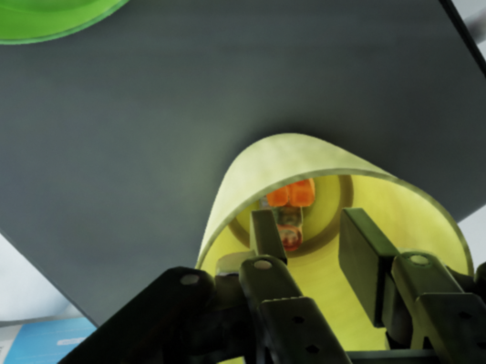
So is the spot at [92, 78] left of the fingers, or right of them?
left
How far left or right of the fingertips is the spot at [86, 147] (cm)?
Probably 8.2 cm left.
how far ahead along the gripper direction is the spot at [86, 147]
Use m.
Around 0.048 m forward.
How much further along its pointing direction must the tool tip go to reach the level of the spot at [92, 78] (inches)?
It's 1.9 in.
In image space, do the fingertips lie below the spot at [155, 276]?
No.
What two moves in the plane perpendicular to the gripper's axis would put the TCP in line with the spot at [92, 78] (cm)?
Shift 7.8 cm left and 4.7 cm up.
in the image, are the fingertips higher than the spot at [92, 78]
No.
